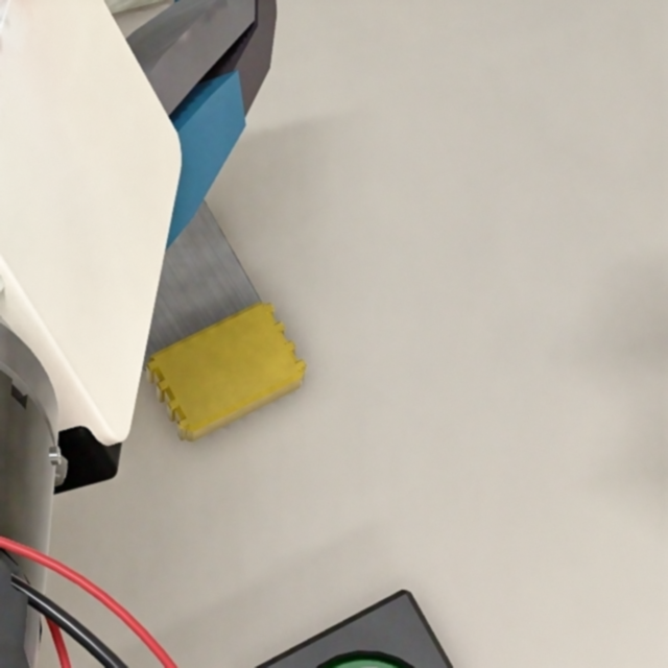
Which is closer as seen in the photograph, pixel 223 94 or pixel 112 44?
pixel 112 44

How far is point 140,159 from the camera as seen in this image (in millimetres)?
508

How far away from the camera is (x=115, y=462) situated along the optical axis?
18.16 inches

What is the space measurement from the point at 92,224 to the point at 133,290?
0.060ft

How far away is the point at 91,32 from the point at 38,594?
0.16m

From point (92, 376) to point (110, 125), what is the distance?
0.216ft

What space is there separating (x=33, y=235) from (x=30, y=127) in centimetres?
2.4

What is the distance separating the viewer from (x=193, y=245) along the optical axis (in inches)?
30.78

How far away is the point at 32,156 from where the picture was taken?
453 mm

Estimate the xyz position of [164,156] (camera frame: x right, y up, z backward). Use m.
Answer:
(-0.036, 0.038, -0.522)

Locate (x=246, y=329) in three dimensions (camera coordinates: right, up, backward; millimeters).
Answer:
(-27, 1, -762)

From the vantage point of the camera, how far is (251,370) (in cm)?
75.8

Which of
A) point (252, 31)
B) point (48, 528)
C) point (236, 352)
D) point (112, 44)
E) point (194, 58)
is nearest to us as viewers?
point (48, 528)

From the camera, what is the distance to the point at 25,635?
37.5cm

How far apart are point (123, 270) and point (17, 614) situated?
13.2 centimetres

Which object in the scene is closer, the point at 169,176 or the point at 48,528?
the point at 48,528

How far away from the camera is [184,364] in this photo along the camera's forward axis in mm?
757

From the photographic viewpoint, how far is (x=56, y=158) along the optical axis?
46.4 cm

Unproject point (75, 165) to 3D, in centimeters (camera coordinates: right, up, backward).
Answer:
(-5.0, 3.3, -47.2)

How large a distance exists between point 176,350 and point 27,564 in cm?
37.6

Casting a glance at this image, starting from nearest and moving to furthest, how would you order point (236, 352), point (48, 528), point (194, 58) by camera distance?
point (48, 528), point (194, 58), point (236, 352)

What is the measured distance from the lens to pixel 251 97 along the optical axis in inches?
23.81

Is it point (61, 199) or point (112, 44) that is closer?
point (61, 199)
